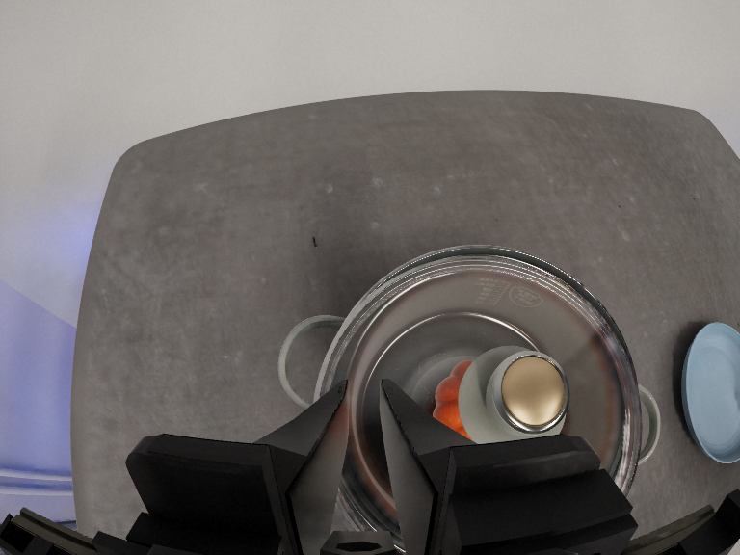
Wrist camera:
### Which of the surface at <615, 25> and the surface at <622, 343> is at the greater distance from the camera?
the surface at <615, 25>

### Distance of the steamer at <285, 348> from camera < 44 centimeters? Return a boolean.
true

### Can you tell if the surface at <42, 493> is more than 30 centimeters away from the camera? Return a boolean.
true

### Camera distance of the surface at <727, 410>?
32.0 centimeters

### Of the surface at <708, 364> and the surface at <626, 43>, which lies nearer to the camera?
the surface at <708, 364>

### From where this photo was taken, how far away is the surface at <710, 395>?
33.3 centimeters

